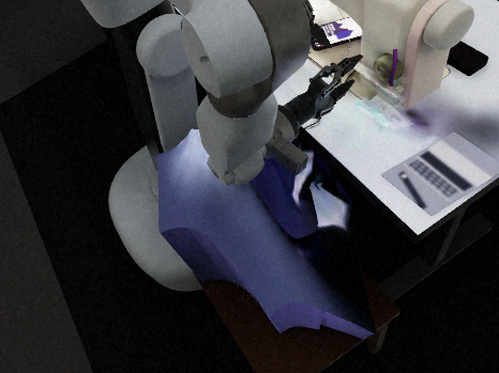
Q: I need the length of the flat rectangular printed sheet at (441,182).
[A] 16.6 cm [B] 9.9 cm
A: [A]
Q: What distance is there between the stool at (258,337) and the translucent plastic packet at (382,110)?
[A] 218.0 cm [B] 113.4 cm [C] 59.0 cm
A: [C]
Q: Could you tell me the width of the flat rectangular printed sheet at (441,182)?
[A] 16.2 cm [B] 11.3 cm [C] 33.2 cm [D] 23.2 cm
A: [B]
